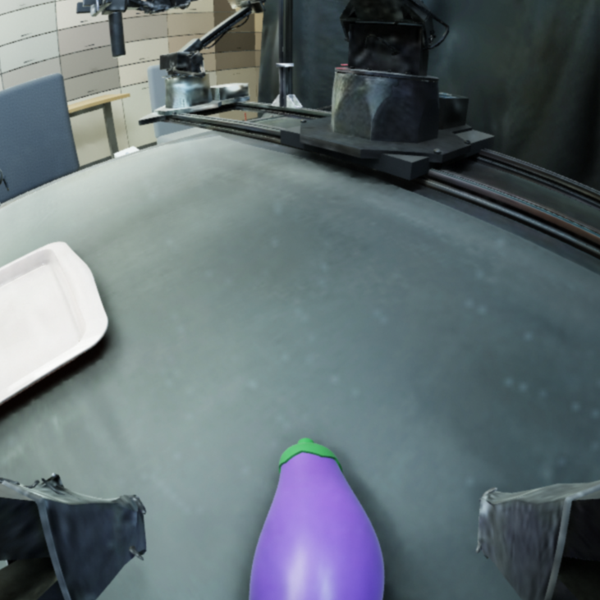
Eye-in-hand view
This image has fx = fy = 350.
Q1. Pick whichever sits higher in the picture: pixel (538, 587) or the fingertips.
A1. The fingertips are higher in the picture.

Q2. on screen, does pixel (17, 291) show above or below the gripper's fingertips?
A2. Pixel (17, 291) appears above the gripper's fingertips in the photo.

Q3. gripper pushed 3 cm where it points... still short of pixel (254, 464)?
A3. yes

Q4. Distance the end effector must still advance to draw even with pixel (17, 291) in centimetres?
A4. Only counting the approach direction, pixel (17, 291) is forward of the fingertip plane by 12.6 cm.

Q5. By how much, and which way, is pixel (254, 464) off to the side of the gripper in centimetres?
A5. The side-to-side move that centers the gripper on pixel (254, 464) is 2.2 cm left.

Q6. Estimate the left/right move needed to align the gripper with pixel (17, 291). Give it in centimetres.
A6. The left/right displacement of pixel (17, 291) relative to the tool tip is 21.5 cm left.

